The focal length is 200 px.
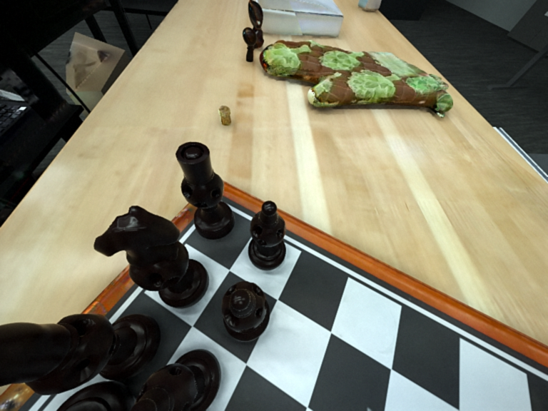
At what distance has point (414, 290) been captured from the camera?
0.150m

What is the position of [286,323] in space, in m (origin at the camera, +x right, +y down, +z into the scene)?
(0.008, 0.077, 0.131)

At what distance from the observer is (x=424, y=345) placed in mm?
131

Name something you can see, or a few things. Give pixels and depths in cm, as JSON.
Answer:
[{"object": "dark pawn", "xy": [247, 318], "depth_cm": 8.4}, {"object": "dark knight", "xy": [154, 237], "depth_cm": 7.2}, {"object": "dark bishop", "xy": [71, 364], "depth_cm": 6.9}, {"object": "dark rook", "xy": [217, 215], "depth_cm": 14.8}, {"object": "white box", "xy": [307, 22], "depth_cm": 44.4}]

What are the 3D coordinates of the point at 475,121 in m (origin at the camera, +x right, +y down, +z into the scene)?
(0.330, -0.137, 0.328)

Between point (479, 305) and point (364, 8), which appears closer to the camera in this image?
point (479, 305)

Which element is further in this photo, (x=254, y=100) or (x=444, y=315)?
(x=254, y=100)

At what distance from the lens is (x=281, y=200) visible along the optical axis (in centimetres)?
20.8

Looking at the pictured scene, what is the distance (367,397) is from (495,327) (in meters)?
0.108

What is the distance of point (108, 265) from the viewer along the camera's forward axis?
6.24 inches

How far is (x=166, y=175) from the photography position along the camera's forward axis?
0.692 ft

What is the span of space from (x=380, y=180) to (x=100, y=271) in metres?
0.284

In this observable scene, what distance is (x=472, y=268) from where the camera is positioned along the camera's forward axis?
0.186 m

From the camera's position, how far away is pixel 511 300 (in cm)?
17.3

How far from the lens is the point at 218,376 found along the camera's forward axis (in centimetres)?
10.7

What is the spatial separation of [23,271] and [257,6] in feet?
1.570

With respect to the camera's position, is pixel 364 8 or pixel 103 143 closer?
pixel 103 143

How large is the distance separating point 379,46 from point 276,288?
1.959ft
